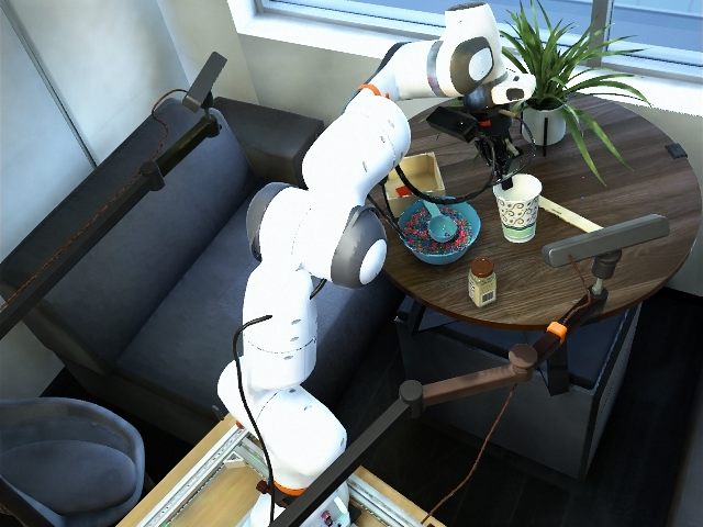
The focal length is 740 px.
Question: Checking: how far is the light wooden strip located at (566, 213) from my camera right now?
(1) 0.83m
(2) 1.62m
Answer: 2

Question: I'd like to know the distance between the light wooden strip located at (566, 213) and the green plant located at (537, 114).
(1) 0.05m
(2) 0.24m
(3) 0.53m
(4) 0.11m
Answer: 2

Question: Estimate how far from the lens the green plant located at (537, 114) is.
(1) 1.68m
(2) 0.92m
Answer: 1

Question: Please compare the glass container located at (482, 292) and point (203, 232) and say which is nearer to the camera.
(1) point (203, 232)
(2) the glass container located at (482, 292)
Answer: 2

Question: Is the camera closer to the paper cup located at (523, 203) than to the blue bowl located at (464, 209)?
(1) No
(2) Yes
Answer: 2

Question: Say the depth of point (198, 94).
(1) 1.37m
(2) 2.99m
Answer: 1

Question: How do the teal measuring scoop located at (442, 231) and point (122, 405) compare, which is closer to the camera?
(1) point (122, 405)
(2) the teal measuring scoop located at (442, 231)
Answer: 2

